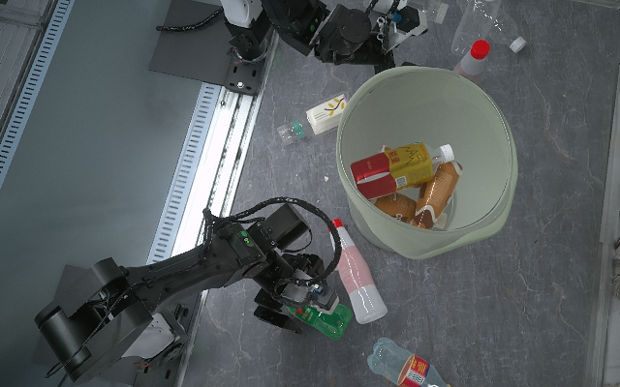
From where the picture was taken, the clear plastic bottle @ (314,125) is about 1094 millimetres away.
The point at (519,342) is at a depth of 1027 millimetres.
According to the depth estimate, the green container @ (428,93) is 923 millimetres from the camera.
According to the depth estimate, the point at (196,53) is 1191 millimetres from the camera.
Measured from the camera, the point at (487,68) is 1177 millimetres away.
